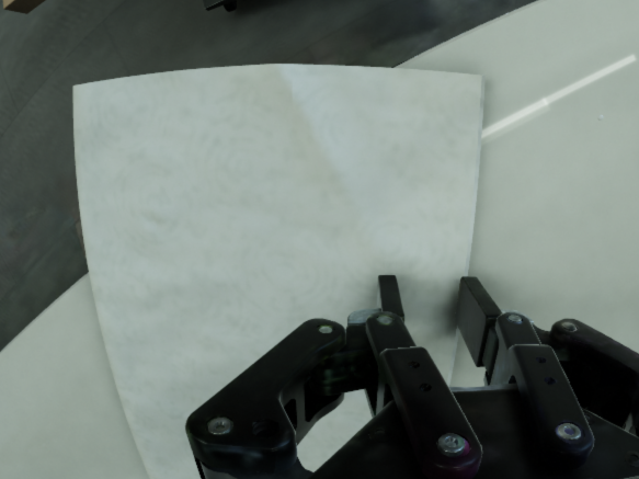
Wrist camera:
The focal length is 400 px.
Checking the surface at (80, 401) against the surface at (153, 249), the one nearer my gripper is the surface at (153, 249).
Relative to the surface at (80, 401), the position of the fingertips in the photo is higher.
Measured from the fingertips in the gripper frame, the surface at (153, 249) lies 121 millimeters left, 20 millimeters up and 5 millimeters forward.
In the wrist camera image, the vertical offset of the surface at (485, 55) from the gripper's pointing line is 101 millimeters up.
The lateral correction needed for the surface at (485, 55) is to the right.
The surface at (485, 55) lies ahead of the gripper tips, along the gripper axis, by 6 millimeters.
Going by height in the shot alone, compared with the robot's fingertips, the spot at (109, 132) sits higher.
